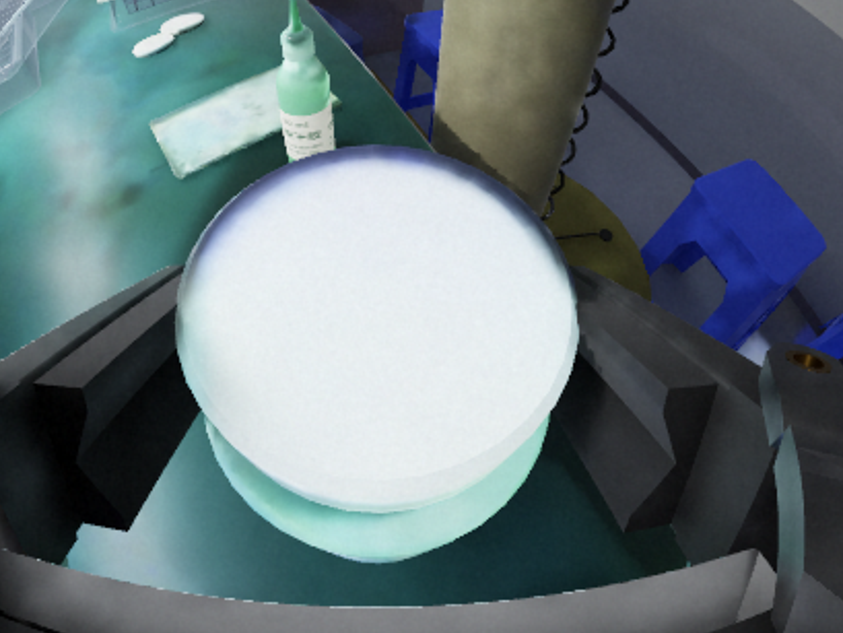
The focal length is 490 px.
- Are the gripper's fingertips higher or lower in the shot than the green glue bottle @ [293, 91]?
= lower
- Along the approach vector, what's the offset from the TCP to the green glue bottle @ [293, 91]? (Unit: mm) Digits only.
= 205
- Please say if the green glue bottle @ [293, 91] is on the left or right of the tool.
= left
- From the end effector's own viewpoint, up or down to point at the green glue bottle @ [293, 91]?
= up
